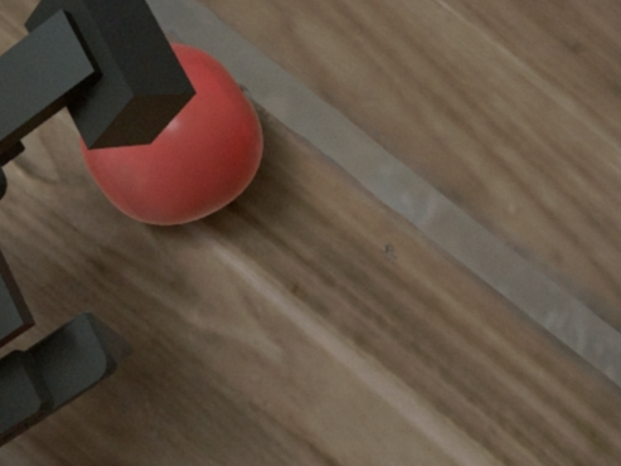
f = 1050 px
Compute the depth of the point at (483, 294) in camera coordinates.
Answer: 48.3cm from the camera.
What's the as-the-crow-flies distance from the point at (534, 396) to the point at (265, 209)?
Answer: Looks like 14.9cm.
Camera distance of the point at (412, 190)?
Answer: Maybe 49.6cm.
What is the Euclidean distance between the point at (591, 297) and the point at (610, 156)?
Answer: Straight line: 7.4cm.
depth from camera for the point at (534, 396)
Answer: Maybe 47.1cm.
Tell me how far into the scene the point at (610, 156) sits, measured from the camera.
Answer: Its depth is about 51.3cm.
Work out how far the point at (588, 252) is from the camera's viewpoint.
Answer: About 49.6cm.
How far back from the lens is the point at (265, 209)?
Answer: 48.5cm, roughly.
